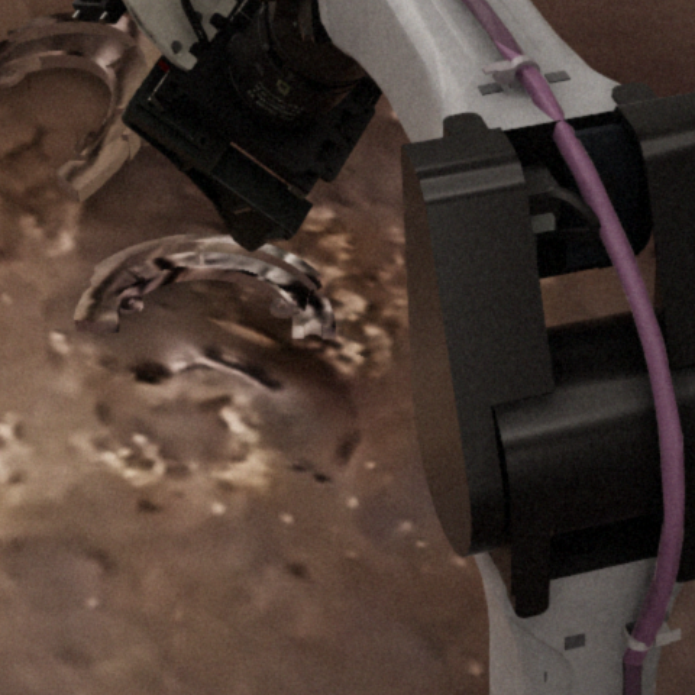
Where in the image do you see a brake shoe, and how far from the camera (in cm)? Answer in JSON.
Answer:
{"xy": [307, 313], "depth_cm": 94.2}

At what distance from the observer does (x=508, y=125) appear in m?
0.493

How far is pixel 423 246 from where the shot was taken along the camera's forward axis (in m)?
0.481

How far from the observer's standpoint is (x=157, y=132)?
2.633 ft

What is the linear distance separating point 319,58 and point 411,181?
0.275 metres

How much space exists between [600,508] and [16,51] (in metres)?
0.640

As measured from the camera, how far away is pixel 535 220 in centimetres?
48.0

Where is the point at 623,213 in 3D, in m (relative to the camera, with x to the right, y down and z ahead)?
(0.083, -0.040, 0.513)

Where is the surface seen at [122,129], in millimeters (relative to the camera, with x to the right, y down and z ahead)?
(-133, -128, 1007)

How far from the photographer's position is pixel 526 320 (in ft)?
1.573

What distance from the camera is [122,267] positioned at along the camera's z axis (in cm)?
95.3

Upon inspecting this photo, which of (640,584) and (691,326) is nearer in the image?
(691,326)

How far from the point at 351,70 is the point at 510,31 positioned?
0.706 ft

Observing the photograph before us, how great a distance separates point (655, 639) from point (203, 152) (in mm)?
369

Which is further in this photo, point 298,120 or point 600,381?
point 298,120

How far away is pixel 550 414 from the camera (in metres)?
0.489

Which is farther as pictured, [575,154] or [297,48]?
[297,48]

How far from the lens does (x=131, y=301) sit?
3.118ft
